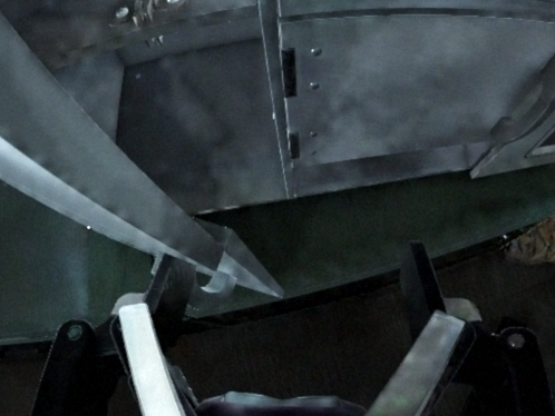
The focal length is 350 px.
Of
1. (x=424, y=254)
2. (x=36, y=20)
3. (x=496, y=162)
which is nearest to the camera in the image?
(x=424, y=254)

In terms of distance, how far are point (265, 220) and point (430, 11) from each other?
1.133 ft

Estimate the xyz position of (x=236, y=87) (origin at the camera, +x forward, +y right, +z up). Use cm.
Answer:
(49.0, -6.1, 17.3)

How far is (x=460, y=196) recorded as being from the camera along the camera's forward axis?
45.6 cm

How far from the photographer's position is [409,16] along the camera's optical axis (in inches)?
6.29

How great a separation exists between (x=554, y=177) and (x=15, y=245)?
2.956 ft

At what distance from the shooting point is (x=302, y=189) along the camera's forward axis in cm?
43.3

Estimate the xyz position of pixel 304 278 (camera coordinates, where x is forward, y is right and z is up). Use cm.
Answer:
(45.0, 3.4, -9.1)

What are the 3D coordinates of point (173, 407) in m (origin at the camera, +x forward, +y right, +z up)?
(0.070, -0.025, -0.045)

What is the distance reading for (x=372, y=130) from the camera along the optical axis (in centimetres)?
28.0

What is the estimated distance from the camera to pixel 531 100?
24.8 cm

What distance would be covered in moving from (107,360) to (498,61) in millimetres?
275

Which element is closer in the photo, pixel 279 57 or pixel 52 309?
pixel 279 57

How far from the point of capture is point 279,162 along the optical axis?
44.7 cm

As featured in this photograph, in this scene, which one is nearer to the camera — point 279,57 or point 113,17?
point 113,17

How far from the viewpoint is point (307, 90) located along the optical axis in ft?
0.719

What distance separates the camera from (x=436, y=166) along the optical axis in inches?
16.84

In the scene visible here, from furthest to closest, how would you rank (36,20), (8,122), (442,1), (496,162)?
(496,162) > (36,20) > (442,1) > (8,122)

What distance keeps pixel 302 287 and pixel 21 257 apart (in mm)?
455

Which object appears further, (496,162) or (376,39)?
(496,162)

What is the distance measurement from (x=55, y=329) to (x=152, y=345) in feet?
1.665

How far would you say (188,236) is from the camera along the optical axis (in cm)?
9.0

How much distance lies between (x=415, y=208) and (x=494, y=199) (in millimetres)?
130
